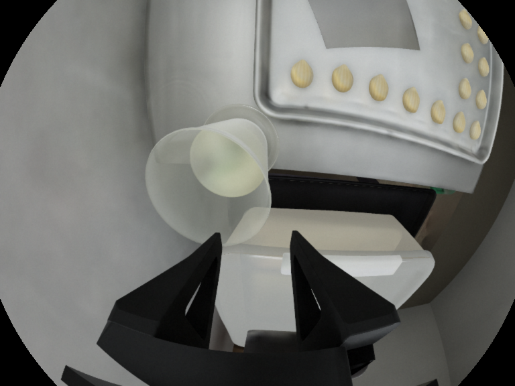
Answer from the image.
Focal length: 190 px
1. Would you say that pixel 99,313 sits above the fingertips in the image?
No.
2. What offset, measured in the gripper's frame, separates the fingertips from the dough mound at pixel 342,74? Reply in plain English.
3.9 inches right, 4.5 inches up and 5.9 inches forward in the gripper frame.
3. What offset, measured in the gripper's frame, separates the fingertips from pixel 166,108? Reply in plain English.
5.6 inches left, 2.7 inches up and 7.7 inches forward in the gripper frame.
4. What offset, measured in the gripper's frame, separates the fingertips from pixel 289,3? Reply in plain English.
1.5 inches right, 8.3 inches up and 6.7 inches forward in the gripper frame.
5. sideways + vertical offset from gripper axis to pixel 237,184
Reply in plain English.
To line the gripper up with pixel 237,184 in its own frame, it should move 1.0 inches left and 0.9 inches down.
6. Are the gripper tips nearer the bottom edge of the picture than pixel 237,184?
Yes.
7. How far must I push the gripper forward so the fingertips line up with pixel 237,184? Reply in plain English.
Still 4.5 inches.
